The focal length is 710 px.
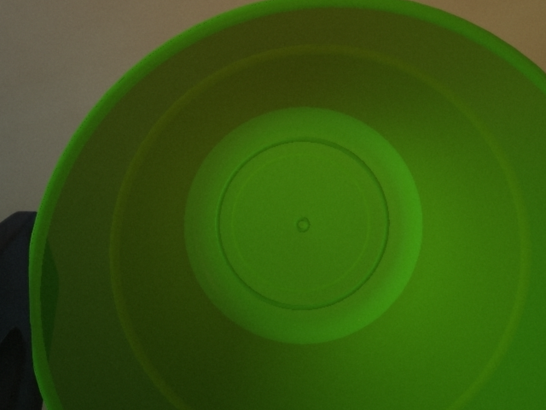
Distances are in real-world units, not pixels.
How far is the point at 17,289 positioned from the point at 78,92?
13.7 cm

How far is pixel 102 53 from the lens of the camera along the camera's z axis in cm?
20.9

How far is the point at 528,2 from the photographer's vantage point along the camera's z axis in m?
0.208

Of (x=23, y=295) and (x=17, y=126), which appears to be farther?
(x=17, y=126)

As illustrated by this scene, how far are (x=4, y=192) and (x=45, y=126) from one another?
0.91 inches

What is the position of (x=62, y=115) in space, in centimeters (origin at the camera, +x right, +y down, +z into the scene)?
(-6.2, -2.6, 21.0)

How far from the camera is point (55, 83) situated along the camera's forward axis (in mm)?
209

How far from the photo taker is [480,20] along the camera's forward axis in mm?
209

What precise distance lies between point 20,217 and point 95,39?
133mm

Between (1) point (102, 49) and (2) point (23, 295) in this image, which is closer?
(2) point (23, 295)

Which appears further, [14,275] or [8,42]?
[8,42]

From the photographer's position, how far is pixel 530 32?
0.685ft

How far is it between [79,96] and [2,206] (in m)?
0.040

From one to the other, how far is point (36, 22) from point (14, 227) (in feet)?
0.465

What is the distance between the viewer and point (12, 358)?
85mm

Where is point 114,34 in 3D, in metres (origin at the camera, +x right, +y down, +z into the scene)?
(-0.047, -0.050, 0.209)

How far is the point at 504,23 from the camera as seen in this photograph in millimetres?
209

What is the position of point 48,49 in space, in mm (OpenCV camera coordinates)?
(-66, -46, 209)

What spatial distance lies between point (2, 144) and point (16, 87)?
1.7 cm

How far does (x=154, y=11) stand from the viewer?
208 millimetres

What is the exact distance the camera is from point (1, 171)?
0.691 ft
